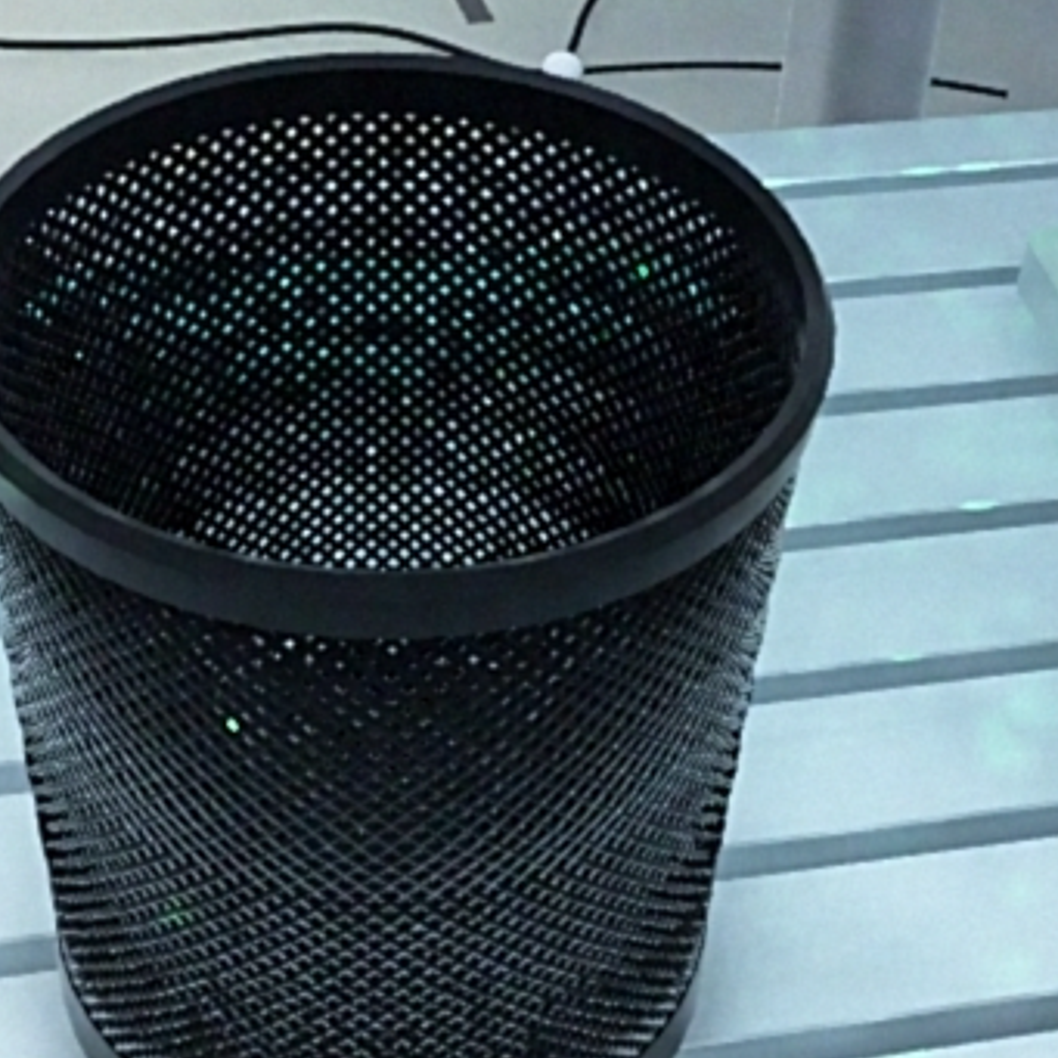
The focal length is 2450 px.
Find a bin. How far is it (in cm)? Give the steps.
Position in the image: (246, 851)
Edges: (12, 700), (784, 540)
Size in the image = sqrt((784 - 12)^2 + (700 - 540)^2) = 788 px
Actual size: about 7.7 cm
Distance from the camera = focal length * actual size / size in the image = 2450 * 7.7 / 788 = 23.9 cm
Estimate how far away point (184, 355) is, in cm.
27.9
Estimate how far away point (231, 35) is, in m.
1.839
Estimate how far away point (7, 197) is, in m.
0.243
